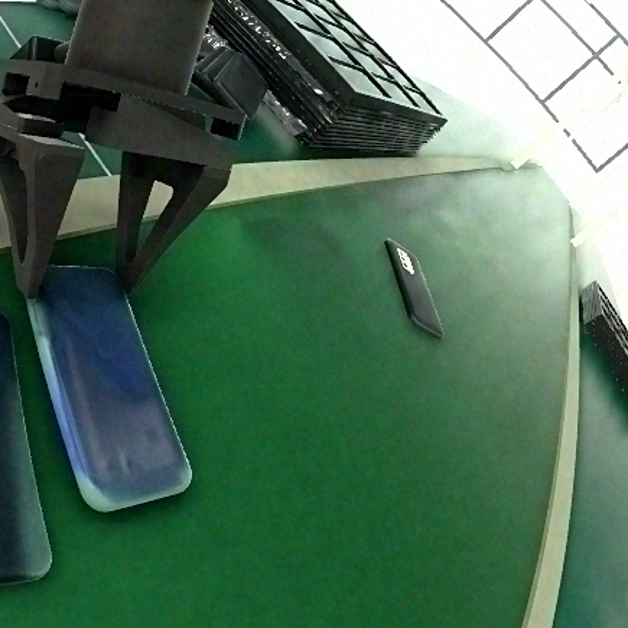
Of the spot at 400,367 and the spot at 152,312, the camera is closer to the spot at 152,312.
Of the dark blue slab at 119,399 and the spot at 521,569, the camera is closer to the dark blue slab at 119,399.
Of the spot at 70,523 and the spot at 94,283, the camera is closer to the spot at 70,523.
Measured from the camera, the spot at 123,338 is 0.24 m away.
